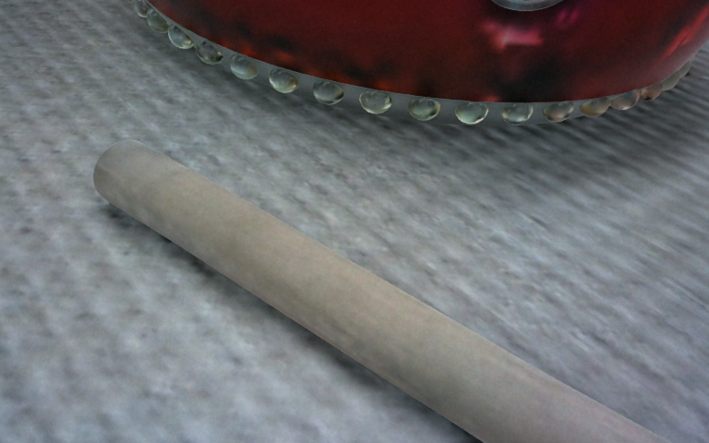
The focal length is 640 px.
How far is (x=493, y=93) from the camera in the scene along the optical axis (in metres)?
0.178

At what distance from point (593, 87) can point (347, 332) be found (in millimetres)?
116

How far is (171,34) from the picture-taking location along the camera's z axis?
7.82 inches

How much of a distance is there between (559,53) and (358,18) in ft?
0.175

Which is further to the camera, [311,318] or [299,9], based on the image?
[299,9]

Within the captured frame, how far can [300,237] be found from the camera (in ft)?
0.400

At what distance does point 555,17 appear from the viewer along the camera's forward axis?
0.159 meters

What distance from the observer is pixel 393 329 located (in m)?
0.108

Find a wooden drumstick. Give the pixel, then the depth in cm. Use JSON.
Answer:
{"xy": [253, 253], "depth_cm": 12.0}

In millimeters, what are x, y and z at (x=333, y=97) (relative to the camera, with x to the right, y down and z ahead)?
(-6, -35, 181)

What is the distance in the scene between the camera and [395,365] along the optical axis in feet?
0.352

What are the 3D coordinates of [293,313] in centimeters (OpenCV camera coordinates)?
(-1.1, 1.7, 11.7)

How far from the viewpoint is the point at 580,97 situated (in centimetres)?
18.7

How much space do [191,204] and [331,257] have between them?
0.031 m

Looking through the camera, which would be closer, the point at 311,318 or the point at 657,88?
the point at 311,318

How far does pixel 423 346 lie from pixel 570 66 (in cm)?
10.3

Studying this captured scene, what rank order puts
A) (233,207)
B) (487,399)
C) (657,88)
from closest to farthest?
(487,399), (233,207), (657,88)

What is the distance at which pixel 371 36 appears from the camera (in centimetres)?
16.4
